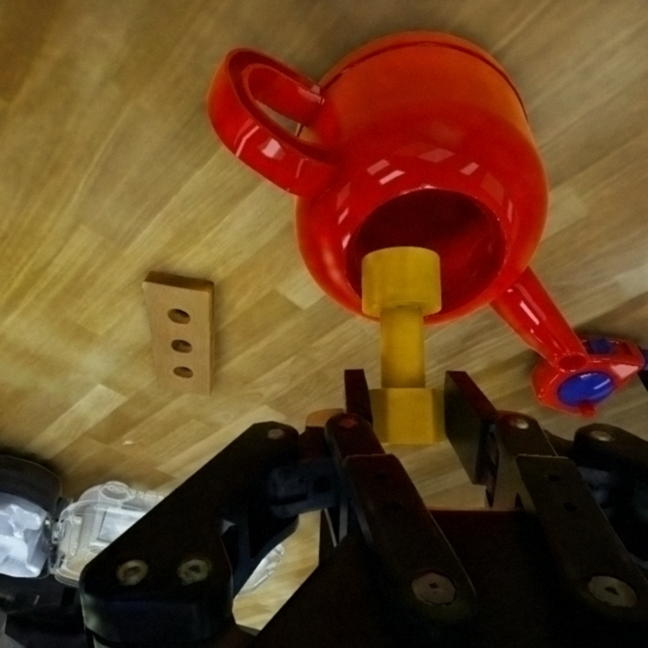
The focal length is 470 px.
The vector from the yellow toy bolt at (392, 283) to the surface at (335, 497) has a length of 7.3 centimeters.
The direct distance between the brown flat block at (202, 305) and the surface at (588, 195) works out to 23.0 centimeters.
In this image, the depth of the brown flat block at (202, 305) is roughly 29.9 centimeters.
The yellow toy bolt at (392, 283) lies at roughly 15.9 centimeters from the camera.
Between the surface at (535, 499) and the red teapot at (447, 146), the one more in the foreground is the surface at (535, 499).
